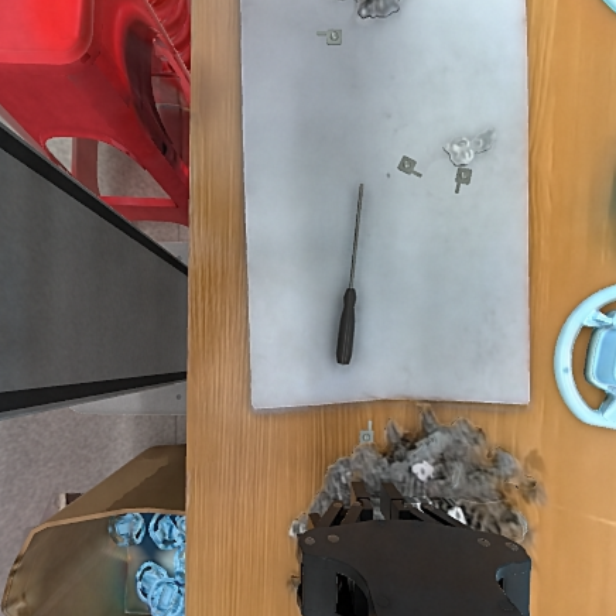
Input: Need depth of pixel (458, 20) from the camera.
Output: 0.237 metres
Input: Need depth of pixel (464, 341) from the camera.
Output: 0.196 metres
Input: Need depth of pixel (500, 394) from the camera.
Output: 0.189 metres
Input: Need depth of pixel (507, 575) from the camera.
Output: 0.088 metres
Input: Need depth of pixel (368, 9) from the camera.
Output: 0.236 metres
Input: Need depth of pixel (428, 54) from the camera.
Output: 0.233 metres
